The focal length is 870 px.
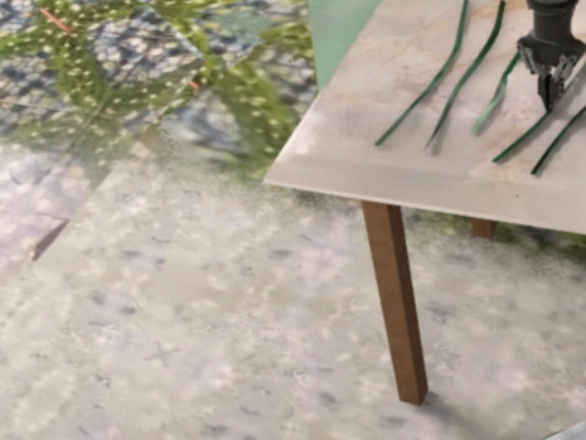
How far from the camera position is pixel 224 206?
85.93 inches

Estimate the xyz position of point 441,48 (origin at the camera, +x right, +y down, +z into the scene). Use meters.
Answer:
(0.247, -0.285, 1.456)

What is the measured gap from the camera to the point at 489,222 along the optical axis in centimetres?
192.3

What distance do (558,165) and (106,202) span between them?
136.4 centimetres

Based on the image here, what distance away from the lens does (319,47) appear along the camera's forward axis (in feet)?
6.243

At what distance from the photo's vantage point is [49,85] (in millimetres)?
2688

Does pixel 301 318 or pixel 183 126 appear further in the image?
pixel 183 126

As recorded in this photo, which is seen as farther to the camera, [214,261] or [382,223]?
[214,261]

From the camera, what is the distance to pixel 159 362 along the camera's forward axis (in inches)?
74.57

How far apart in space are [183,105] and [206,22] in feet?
1.377

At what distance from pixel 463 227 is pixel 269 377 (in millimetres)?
567

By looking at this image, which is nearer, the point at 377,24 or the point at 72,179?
the point at 377,24

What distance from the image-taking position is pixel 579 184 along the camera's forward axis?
117.0 cm

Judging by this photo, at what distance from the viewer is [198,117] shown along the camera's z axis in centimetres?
244.3

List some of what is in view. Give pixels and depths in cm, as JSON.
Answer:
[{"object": "green strip", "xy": [475, 127], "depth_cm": 128.6}]

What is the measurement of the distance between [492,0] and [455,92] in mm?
272

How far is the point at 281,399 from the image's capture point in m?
1.783

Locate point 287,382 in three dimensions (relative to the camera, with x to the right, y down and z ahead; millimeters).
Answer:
(-11, 338, 1808)
